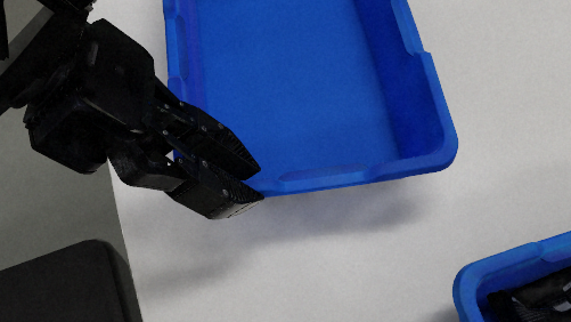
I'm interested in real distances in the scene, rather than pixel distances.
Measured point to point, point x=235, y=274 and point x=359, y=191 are 142 millimeters apart.
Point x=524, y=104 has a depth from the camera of 532 millimeters.
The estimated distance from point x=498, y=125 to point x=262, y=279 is 294 millimeters.
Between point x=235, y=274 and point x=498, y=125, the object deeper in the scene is point x=498, y=125.
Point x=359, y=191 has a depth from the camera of 478 millimeters.
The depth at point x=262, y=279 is 437 millimeters.
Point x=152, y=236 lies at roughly 449 millimeters from the camera.
